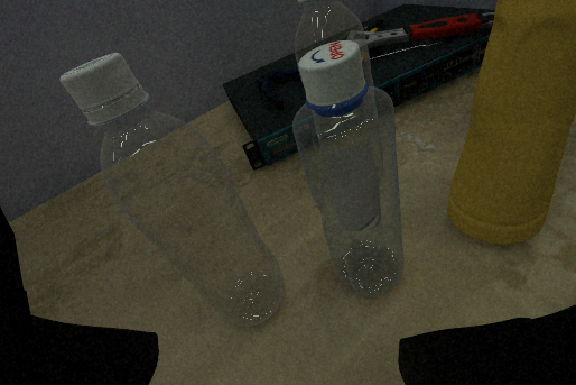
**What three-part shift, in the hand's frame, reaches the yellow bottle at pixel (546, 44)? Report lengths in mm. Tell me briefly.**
133 mm right, 110 mm up and 60 mm forward in the hand's frame.

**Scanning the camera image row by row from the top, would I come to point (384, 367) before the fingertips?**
No.

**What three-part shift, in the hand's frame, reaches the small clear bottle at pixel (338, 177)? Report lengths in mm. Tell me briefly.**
34 mm right, 43 mm up and 62 mm forward in the hand's frame.

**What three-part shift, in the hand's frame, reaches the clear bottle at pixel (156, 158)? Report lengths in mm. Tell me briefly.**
59 mm left, 55 mm up and 50 mm forward in the hand's frame.

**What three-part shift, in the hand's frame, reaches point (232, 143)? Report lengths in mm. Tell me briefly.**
75 mm left, 36 mm up and 408 mm forward in the hand's frame.

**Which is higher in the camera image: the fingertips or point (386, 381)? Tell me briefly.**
The fingertips are higher in the camera image.

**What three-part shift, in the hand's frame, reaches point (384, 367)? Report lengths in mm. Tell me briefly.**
73 mm right, 87 mm down and 70 mm forward in the hand's frame.

